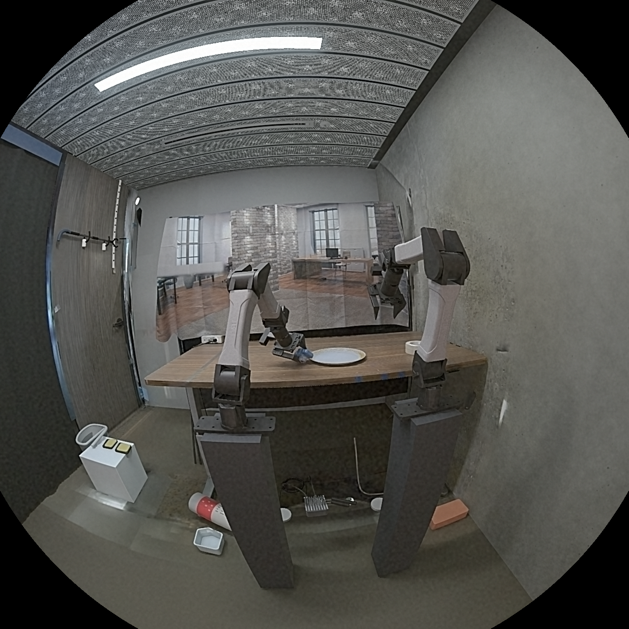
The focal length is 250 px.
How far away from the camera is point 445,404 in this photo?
0.57 metres

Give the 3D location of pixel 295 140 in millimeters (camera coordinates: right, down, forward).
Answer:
(-157, -1412, 1669)

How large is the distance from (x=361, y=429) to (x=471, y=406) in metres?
1.11

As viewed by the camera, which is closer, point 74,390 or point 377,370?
point 377,370

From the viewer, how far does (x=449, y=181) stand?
1.08 metres

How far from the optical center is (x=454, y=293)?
488mm

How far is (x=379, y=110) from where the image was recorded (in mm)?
1255

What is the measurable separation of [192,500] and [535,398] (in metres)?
1.62

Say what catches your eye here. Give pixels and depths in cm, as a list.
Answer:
- tub [214,545]: 76.9 cm
- plate [334,356]: 114.2 cm
- orange block [442,514]: 85.6 cm

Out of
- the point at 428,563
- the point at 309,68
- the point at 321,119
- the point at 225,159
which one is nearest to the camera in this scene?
the point at 428,563

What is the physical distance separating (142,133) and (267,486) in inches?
85.60

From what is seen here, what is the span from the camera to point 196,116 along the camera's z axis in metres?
1.16

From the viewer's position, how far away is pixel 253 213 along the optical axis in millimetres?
1440

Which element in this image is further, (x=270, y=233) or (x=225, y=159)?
(x=225, y=159)

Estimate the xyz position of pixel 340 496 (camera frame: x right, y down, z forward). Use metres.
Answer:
(0.151, 1.064, 1.176)

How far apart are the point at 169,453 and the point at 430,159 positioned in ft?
9.04

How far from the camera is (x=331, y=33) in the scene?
0.61m

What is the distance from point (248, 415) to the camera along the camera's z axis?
23.66 inches
